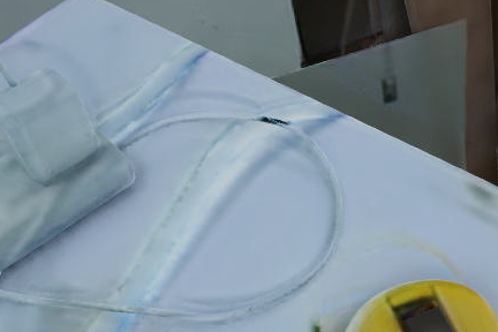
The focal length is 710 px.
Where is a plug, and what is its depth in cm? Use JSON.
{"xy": [66, 129], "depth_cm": 32.3}
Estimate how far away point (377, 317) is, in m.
0.271
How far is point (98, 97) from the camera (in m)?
0.401
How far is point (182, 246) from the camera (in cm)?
33.4
